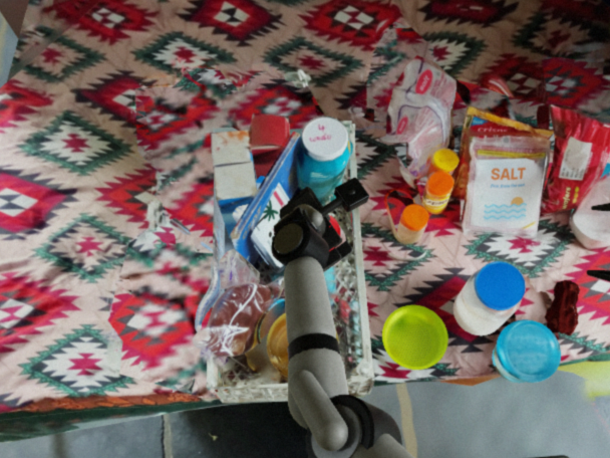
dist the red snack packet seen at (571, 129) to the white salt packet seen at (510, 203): 172 millimetres.
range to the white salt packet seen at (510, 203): 1192 millimetres.
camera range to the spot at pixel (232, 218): 1146 millimetres.
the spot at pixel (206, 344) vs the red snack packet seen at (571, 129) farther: The red snack packet seen at (571, 129).
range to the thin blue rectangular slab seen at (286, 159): 1103 millimetres.
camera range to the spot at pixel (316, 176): 1160 millimetres.
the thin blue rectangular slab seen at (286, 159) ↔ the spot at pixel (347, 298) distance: 289 millimetres.
